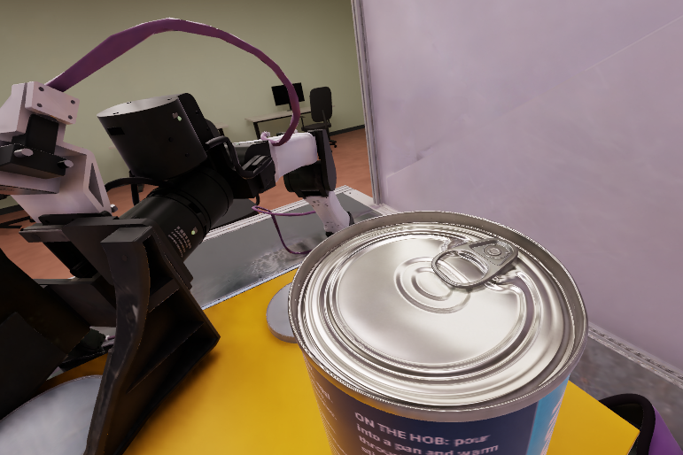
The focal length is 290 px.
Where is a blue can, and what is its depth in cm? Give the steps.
Position in the image: (406, 382)
Edge pixels: (300, 349), (584, 349)
Size in pixels = 584 − 300 = 284 px
Actual size ≈ 6.5 cm
Distance from the camera = focal length × actual size ÷ size in pixels = 290 × 6.5 ÷ 284 = 6.6 cm
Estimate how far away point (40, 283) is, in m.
0.204
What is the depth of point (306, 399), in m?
0.170
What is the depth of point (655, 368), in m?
0.506
